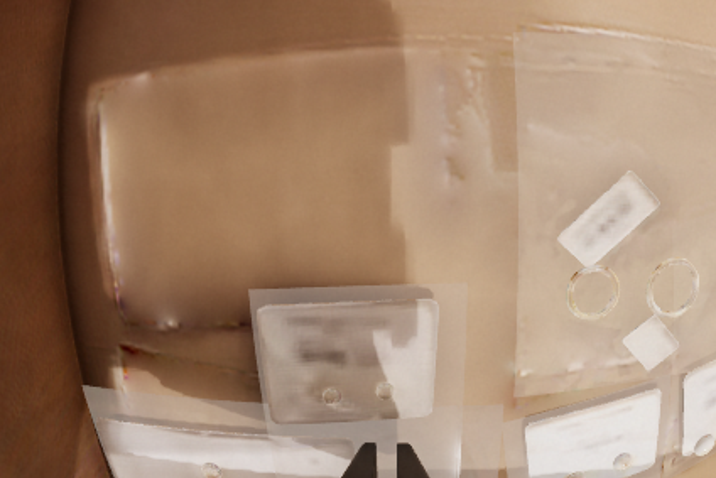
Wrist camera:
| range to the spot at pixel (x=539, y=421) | 4 inches |
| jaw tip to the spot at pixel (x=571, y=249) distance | 3 inches |
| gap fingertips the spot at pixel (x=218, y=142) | 3 inches |
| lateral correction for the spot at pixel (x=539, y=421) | right |
